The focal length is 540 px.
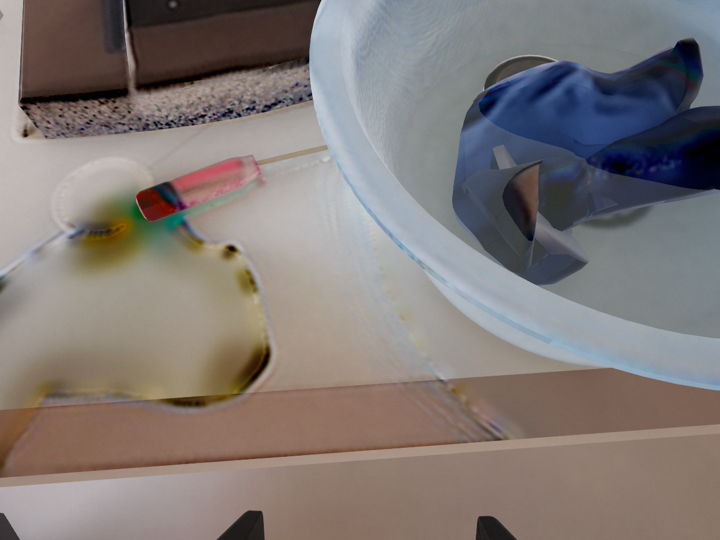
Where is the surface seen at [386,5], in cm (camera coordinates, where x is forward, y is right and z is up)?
(26.2, 1.3, 13.0)

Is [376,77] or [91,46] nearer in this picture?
[376,77]

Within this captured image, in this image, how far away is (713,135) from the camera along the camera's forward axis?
9.07 inches

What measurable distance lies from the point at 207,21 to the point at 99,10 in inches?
3.41

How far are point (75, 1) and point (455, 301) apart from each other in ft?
1.03

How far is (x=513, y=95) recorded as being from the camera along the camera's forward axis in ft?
0.85

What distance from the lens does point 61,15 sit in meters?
0.35

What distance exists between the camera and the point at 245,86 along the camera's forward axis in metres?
0.33

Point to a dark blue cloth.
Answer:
[657,146]

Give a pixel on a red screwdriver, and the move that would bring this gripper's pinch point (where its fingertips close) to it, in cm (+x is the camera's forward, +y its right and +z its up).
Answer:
(234,177), offset (20.9, -7.4, 10.4)

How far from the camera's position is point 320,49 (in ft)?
0.72

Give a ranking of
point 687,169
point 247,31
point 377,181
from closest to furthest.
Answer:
point 377,181 < point 687,169 < point 247,31

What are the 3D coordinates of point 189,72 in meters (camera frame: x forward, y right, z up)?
(0.318, -0.101, 0.117)

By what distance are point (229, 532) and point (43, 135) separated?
13.29 inches

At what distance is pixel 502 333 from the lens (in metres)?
0.26

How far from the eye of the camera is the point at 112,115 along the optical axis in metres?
0.33

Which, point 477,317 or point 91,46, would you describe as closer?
point 477,317

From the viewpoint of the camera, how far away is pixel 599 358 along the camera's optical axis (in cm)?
15.7

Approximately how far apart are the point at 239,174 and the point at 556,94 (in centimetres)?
17.5
